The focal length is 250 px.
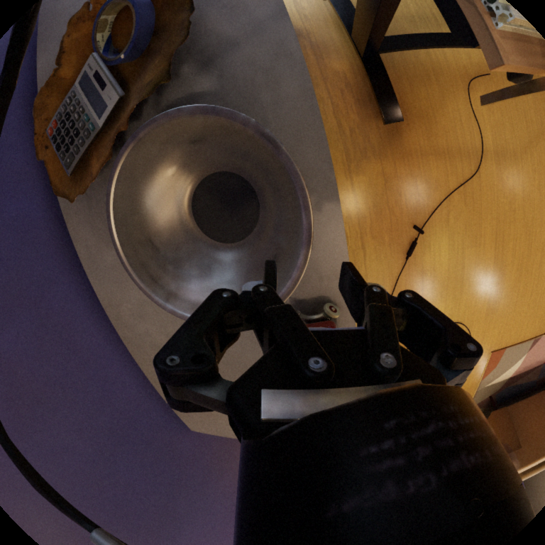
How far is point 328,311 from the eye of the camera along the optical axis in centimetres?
27.3

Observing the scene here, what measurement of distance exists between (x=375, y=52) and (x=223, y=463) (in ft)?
4.76

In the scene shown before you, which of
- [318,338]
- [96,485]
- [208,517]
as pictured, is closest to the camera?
[318,338]

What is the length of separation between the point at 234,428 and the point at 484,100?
50.7 cm

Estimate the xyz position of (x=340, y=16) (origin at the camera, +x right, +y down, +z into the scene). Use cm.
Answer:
(23.5, -88.8, 50.2)

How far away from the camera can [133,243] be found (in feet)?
0.76

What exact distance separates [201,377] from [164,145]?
0.21m

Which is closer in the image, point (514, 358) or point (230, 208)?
point (230, 208)

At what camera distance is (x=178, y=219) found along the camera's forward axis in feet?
0.86

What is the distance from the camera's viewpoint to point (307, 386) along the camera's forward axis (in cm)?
7.1

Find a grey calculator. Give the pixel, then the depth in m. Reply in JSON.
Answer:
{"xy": [101, 88], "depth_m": 0.179}

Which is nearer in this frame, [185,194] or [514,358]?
[185,194]

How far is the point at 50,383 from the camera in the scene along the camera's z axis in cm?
25.8

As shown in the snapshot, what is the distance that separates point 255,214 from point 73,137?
267mm

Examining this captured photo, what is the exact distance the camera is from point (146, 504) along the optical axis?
1.072ft

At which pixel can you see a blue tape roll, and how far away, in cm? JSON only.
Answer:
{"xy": [145, 36], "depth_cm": 15.2}

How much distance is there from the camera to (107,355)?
0.39 metres

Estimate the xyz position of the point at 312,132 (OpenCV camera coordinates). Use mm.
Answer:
(39, -135, 210)

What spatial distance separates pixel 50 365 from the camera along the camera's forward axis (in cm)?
27.0
